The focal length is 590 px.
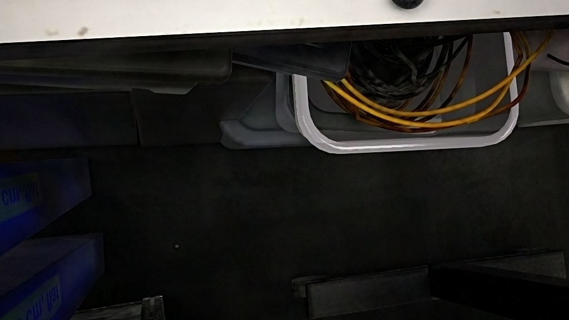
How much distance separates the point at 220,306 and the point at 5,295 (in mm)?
754

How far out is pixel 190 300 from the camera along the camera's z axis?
1.222m

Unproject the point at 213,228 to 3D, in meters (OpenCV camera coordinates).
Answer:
(-0.150, 0.144, 1.247)

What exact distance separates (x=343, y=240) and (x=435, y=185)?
0.255m

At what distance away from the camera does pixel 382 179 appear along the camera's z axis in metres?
1.341

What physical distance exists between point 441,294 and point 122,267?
0.642m

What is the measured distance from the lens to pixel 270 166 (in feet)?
4.223

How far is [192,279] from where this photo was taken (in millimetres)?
1227

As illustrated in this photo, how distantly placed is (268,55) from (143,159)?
2.376ft

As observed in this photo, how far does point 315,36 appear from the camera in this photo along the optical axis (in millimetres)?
421

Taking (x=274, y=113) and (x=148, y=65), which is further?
(x=274, y=113)

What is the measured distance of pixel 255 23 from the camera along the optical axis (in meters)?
0.396

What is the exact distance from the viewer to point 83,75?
525 mm

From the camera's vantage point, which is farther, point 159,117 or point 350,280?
point 350,280

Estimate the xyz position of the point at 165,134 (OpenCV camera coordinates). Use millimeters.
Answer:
(-214, -46, 1074)

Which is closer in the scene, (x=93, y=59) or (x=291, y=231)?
(x=93, y=59)

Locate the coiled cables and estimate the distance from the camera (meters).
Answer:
(382, 65), 0.757 meters

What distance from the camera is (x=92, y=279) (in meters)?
1.004
